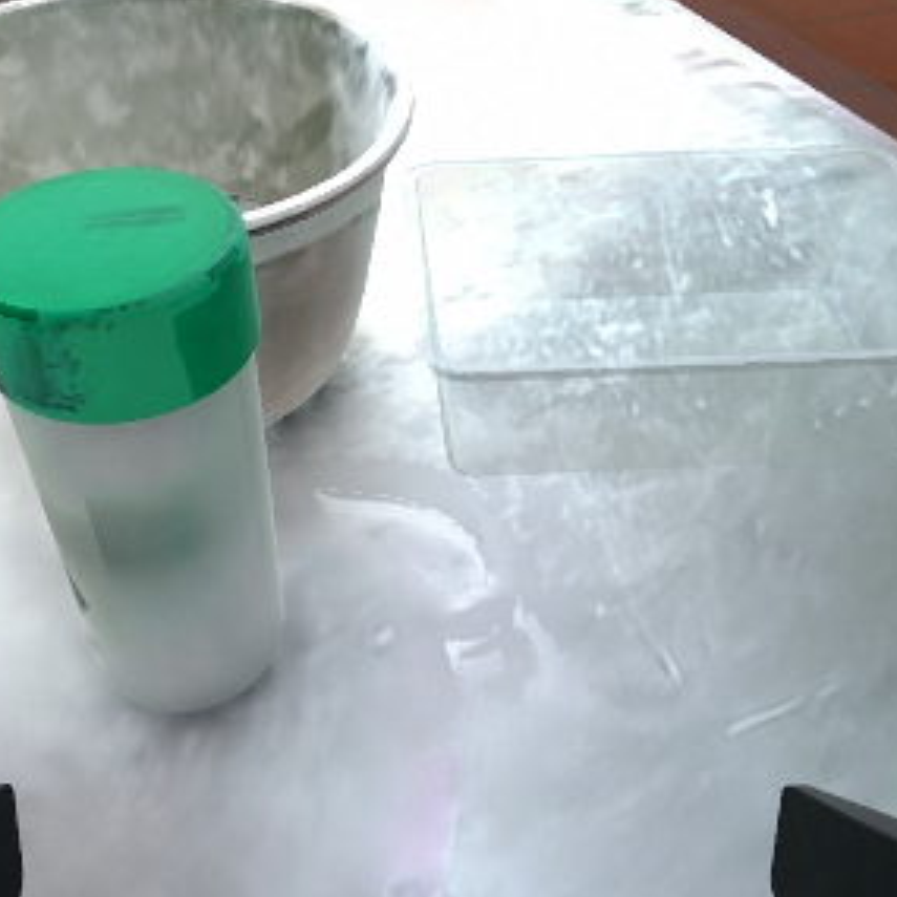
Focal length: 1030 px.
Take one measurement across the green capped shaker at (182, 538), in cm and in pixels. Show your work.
True size ≈ 5.6 cm
Edges: (63, 560), (273, 523)
Apparent size = √((273 - 63)² + (560 - 523)²) = 213 px
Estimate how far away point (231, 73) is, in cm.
42.1
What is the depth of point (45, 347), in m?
0.20
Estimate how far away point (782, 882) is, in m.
0.12
